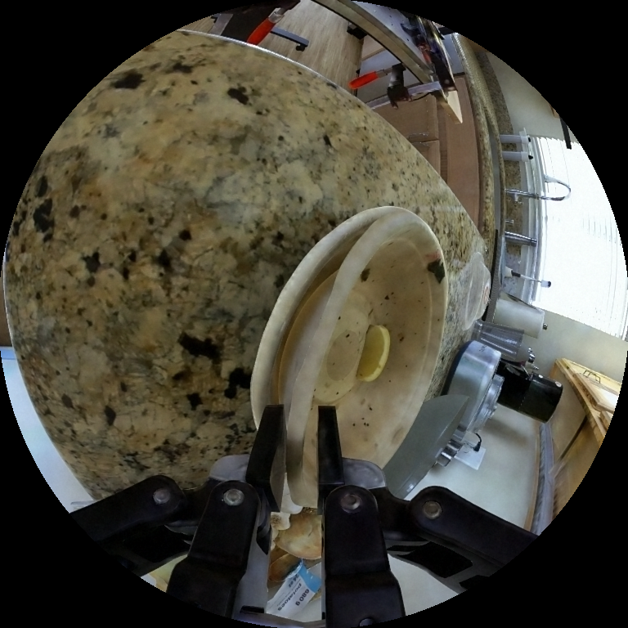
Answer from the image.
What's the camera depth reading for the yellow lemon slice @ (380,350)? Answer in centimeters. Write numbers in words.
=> Nineteen centimetres
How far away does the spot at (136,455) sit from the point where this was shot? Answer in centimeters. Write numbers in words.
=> Ten centimetres
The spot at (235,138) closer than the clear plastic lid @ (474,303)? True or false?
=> True
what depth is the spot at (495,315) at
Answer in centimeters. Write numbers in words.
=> Eighty-five centimetres
